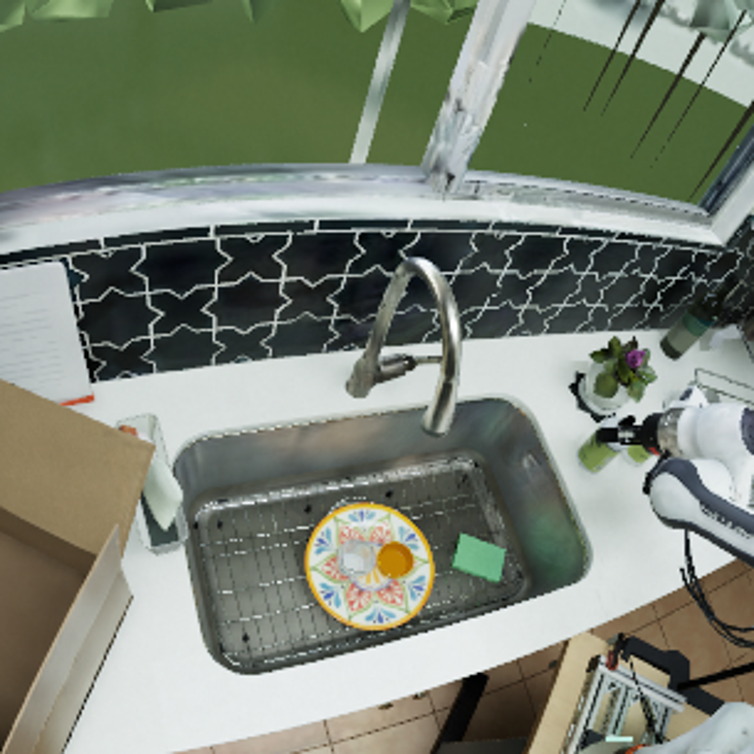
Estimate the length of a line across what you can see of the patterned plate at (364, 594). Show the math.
True size ~ 26.5 cm
Edges: (322, 519), (416, 612)
Apparent size = sqrt((416 - 322)**2 + (612 - 519)**2) = 132 px
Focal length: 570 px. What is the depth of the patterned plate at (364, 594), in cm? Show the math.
Depth = focal length * true size / apparent size = 570 * 26.5 / 132 = 114.4 cm
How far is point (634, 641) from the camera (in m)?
1.114
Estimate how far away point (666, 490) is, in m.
0.681
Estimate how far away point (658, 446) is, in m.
0.813
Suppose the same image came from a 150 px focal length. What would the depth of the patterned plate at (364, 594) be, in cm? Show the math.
Depth = focal length * true size / apparent size = 150 * 26.5 / 132 = 30.1 cm
